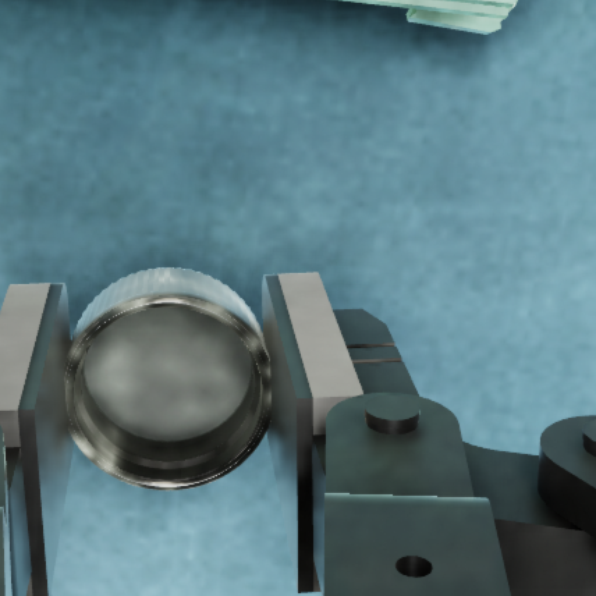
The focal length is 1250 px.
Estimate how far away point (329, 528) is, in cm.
8.9
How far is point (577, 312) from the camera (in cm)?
17.9
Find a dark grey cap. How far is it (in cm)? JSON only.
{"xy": [128, 380], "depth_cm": 16.0}
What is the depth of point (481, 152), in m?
0.172
